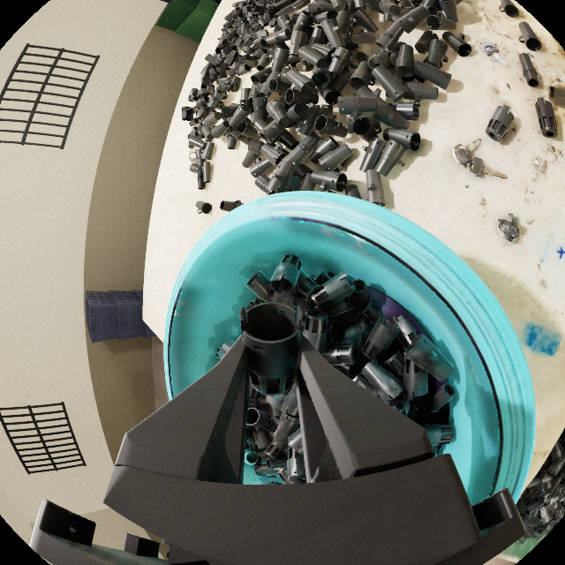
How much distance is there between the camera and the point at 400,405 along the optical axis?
0.613 ft

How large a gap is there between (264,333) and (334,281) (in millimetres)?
144

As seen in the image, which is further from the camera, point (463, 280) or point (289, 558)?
point (463, 280)

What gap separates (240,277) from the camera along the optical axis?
1.070ft

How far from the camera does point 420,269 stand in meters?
0.124

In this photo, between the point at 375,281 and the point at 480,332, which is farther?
the point at 375,281

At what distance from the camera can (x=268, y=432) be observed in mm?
338

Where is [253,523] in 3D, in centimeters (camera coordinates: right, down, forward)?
(-0.5, 4.0, 2.8)

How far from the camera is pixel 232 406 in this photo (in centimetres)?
6.6

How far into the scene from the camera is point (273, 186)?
1.016ft

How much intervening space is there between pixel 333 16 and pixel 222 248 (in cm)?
44.1

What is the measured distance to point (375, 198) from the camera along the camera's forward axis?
0.880 feet

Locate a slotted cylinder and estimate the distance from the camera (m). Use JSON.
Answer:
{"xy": [496, 124], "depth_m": 0.163}

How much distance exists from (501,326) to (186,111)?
0.754 metres

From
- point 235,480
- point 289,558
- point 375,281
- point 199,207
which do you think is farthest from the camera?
point 199,207

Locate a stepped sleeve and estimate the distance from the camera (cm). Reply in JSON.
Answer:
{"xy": [329, 161], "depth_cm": 30.9}

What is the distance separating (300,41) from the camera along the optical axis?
0.264 m

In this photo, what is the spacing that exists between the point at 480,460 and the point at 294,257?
24.9 cm

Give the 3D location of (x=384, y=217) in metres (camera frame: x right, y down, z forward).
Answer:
(0.061, -0.039, 0.138)
